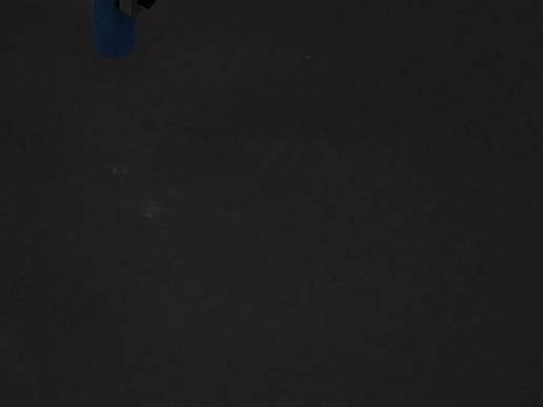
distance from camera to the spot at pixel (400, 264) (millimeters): 777
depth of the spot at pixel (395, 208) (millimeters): 792
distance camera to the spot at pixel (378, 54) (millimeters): 837
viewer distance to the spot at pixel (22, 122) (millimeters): 804
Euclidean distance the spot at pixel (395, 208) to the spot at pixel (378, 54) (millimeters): 78
